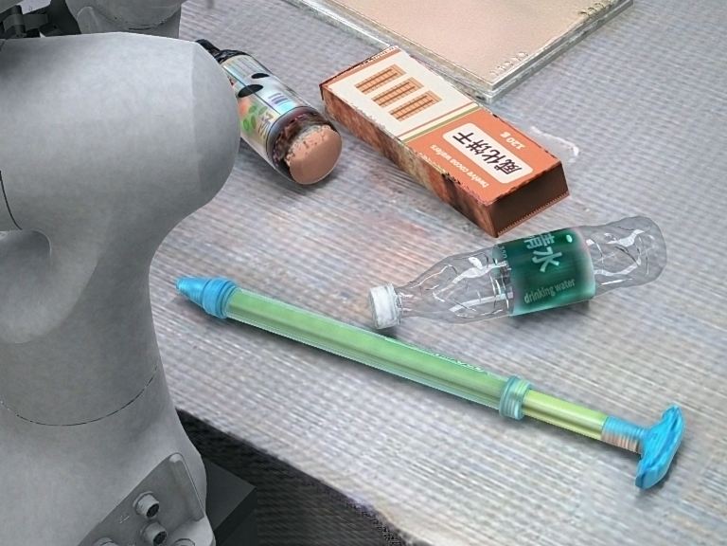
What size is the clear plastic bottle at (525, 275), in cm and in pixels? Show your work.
True size: about 21.4 cm
Opposite edges: (398, 305), (665, 243)
Apparent size = sqrt((665 - 398)^2 + (305 - 243)^2) = 274 px
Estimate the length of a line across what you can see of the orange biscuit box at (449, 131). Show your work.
True size: about 9.1 cm
Opposite edges: (414, 179), (473, 99)
Apparent size = sqrt((473 - 414)^2 + (179 - 99)^2) = 99 px
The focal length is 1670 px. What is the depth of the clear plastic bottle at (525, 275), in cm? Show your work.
Depth = focal length * true size / apparent size = 1670 * 21.4 / 274 = 130.4 cm
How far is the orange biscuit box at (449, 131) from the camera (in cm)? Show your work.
Depth = focal length * true size / apparent size = 1670 * 9.1 / 99 = 153.5 cm
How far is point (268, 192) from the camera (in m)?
1.438
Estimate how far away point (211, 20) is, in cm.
162.6
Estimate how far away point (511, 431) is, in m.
1.232
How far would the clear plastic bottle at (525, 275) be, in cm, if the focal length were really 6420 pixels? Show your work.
Depth = focal length * true size / apparent size = 6420 * 21.4 / 274 = 501.4 cm
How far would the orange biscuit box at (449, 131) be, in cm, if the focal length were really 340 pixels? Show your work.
Depth = focal length * true size / apparent size = 340 * 9.1 / 99 = 31.3 cm
